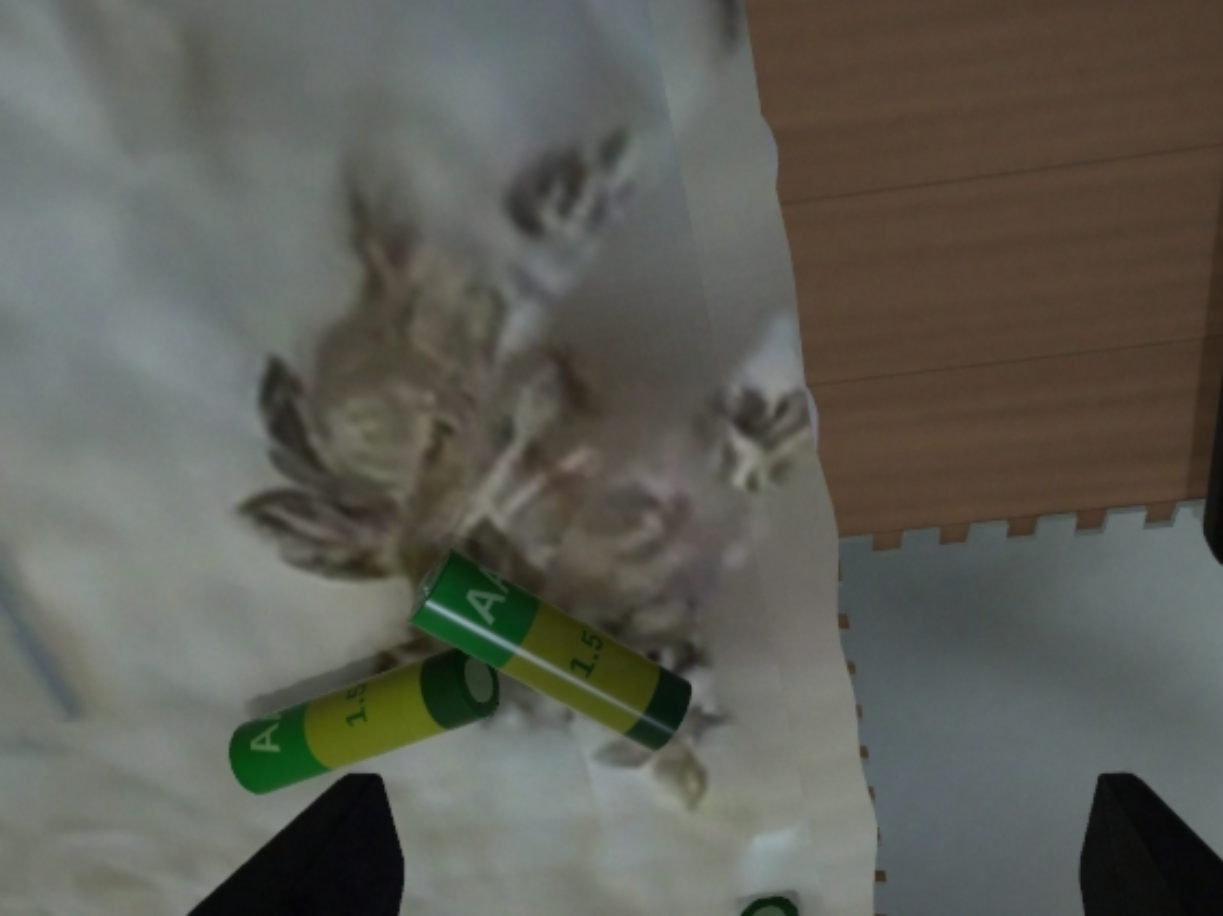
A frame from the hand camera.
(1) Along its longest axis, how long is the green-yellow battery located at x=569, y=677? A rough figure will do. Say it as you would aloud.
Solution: Five centimetres
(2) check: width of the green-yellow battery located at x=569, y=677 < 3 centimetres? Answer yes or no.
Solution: Yes
